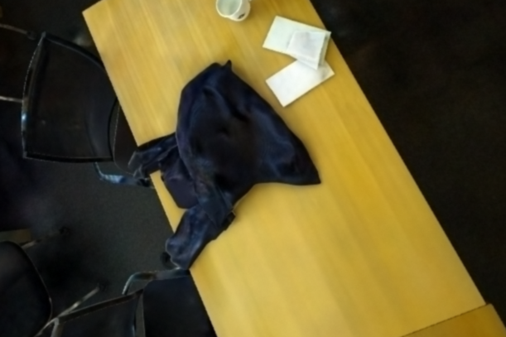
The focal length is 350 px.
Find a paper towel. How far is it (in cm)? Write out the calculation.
Location: (310, 44)
Endpoints: (289, 43), (321, 51)
Span in pixels = sqrt((321 - 289)**2 + (51 - 43)**2) = 33 px
Actual span ~ 10.8 cm
Depth = focal length * actual span / span in pixels = 350 * 10.8 / 33 = 114.5 cm
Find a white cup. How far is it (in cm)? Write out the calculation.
Location: (225, 5)
Endpoints: (217, 0), (249, 5)
Span in pixels = sqrt((249 - 217)**2 + (5 - 0)**2) = 32 px
Actual span ~ 11.1 cm
Depth = focal length * actual span / span in pixels = 350 * 11.1 / 32 = 121.4 cm
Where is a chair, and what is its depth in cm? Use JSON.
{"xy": [9, 309], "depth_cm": 161.6}
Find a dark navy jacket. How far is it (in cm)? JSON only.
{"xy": [222, 111], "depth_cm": 115.4}
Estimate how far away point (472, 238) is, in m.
1.624
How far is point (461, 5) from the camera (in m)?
1.739
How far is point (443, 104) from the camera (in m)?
1.712
